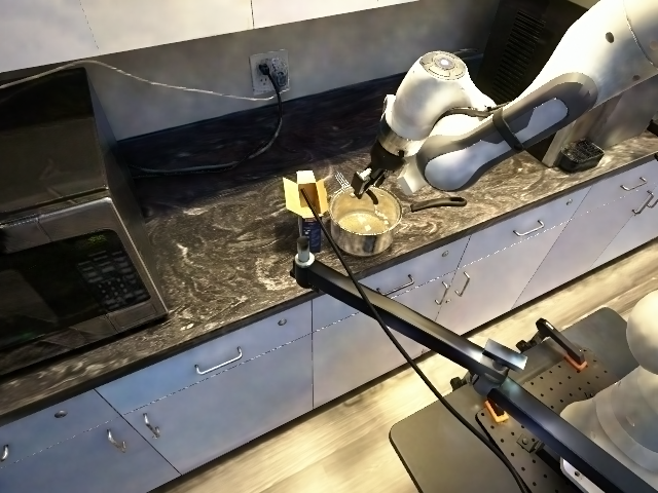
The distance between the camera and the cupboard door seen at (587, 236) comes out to 162 cm.
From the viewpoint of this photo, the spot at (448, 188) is 64 cm away.
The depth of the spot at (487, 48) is 130 cm.
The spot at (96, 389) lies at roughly 84 cm from the camera.
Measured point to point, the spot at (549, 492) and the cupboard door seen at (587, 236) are 123 cm apart.
